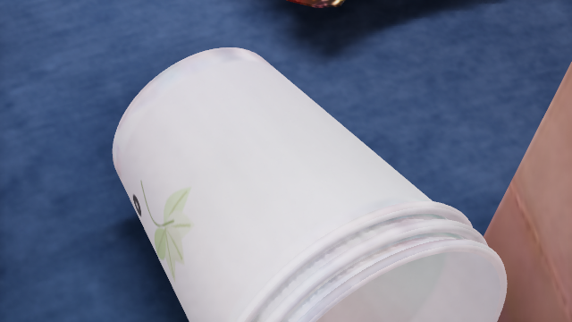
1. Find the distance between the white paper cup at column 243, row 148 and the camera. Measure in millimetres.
Approx. 322 millimeters.
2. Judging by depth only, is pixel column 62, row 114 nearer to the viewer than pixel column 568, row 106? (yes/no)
No.
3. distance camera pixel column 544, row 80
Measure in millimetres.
Approx. 432 millimeters.
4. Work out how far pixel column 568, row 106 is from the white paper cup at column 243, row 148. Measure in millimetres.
Approx. 79 millimeters.
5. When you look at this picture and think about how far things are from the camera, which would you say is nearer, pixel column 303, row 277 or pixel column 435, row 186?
Pixel column 303, row 277.
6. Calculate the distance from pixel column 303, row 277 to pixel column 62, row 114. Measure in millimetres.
Approx. 133 millimeters.
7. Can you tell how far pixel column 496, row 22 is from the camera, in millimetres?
Approx. 445 millimeters.
